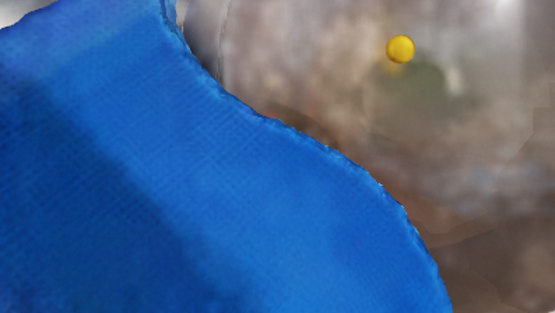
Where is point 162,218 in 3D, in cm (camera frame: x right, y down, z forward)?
(-2.0, 1.1, 7.0)

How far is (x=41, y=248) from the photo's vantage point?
71 millimetres

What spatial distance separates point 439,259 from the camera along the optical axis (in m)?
0.11

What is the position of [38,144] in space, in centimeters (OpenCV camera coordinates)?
(-4.4, -0.4, 7.3)

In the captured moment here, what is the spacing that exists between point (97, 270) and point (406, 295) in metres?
0.06

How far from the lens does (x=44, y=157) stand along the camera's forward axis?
0.07 meters

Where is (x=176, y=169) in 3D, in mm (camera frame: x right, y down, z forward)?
(-19, 1, 71)

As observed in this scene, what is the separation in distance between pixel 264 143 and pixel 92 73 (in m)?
0.04

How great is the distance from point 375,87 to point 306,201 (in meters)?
0.10

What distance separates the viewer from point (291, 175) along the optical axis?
0.230 ft

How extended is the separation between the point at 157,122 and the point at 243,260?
1.32 inches

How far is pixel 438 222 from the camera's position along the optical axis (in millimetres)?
119

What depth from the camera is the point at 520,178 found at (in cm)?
11.5

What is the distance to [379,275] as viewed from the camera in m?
0.07

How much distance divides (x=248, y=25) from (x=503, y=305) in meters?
0.11

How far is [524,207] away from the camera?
0.11 metres

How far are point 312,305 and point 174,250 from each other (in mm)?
28

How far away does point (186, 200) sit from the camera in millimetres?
70
